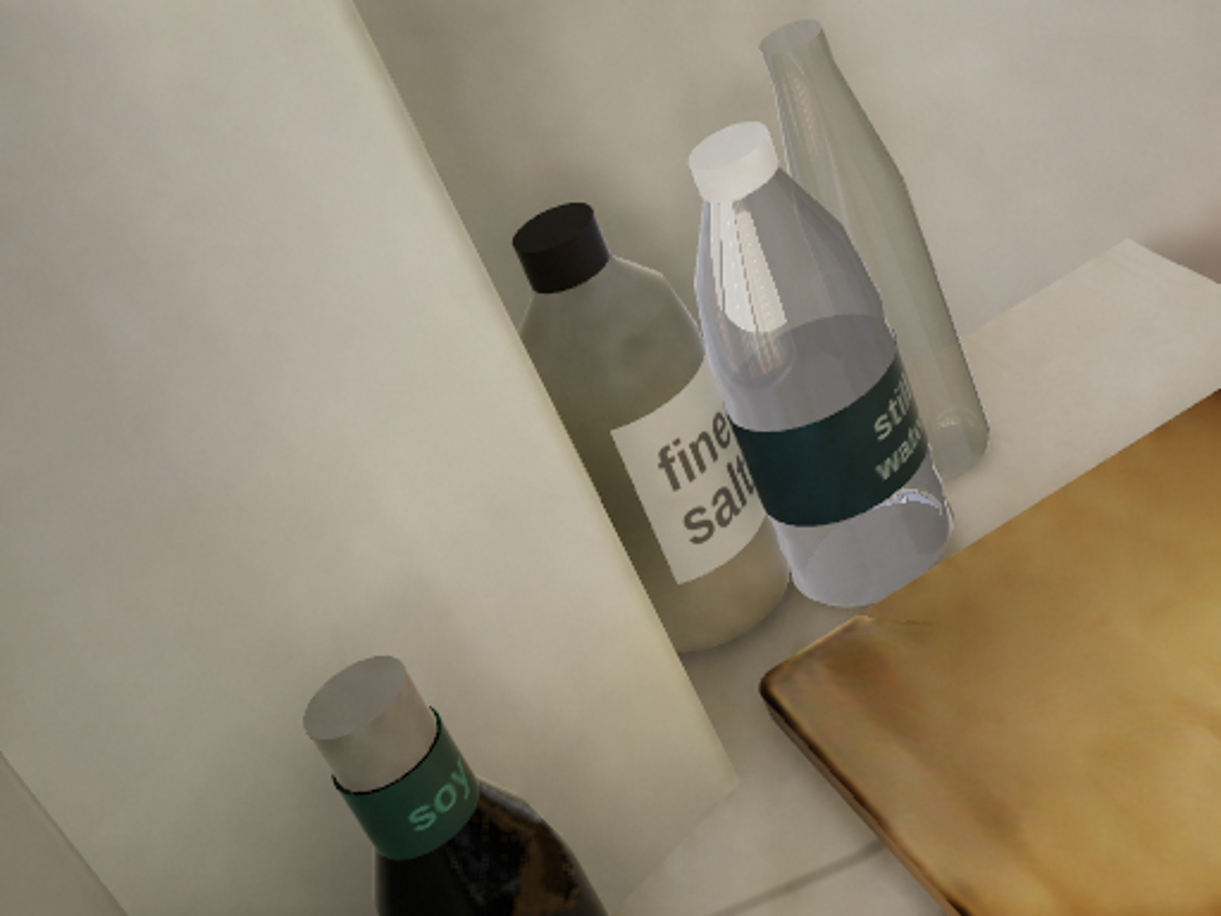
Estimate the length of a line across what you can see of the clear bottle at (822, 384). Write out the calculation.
Real span ≈ 8.0 cm
Edge pixels: (730, 419), (903, 355)
Span in the image = √((903 − 730)² + (419 − 355)²) = 184 px
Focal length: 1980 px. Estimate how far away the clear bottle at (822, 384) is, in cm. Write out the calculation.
Distance from the camera = focal length × real span ÷ span in the image = 1980 × 8.0 ÷ 184 = 86.1 cm
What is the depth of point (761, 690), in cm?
84.6
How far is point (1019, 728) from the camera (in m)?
0.771
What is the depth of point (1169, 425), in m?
0.880
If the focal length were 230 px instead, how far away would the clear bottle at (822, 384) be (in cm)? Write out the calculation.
Distance from the camera = focal length × real span ÷ span in the image = 230 × 8.0 ÷ 184 = 10.0 cm
